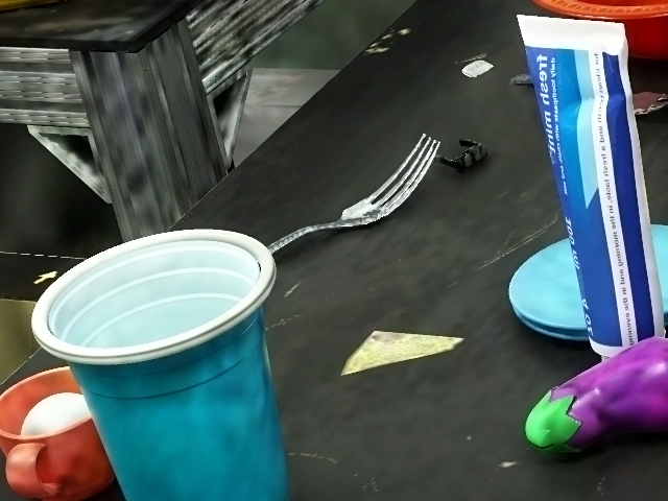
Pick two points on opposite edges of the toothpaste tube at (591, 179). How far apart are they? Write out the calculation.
Physical size ~ 3.8 cm
Edges: (557, 187), (642, 168)
Apparent size = sqrt((642 - 557)**2 + (187 - 168)**2) = 87 px
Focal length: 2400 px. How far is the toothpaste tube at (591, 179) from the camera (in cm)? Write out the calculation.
Distance from the camera = focal length * physical size / apparent size = 2400 * 3.8 / 87 = 104.8 cm
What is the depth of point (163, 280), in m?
1.012
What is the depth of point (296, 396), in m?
1.113
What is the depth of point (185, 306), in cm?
101.5
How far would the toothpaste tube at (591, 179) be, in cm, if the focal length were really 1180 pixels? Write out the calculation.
Distance from the camera = focal length * physical size / apparent size = 1180 * 3.8 / 87 = 51.5 cm
